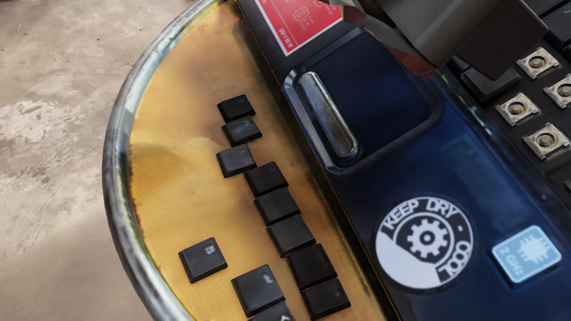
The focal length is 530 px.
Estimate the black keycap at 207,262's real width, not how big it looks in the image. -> 0.7 inches
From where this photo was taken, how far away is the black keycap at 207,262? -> 9.2 inches
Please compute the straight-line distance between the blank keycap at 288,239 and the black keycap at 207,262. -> 1.5 inches
